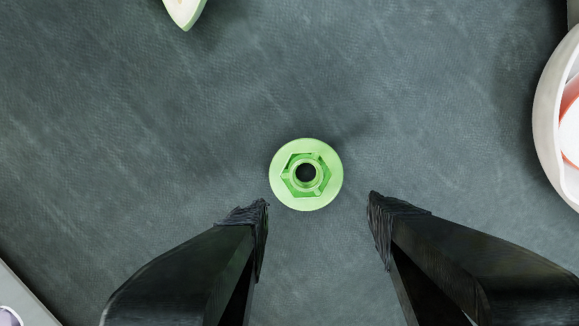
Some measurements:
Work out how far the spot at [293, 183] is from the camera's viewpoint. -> 176 mm
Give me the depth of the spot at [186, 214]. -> 193 mm
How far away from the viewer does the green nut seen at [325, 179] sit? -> 183 mm
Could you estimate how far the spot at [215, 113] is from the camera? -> 183 mm
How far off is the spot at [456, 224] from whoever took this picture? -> 107 mm
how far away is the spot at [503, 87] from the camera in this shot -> 181 mm
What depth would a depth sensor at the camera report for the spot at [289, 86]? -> 181 mm
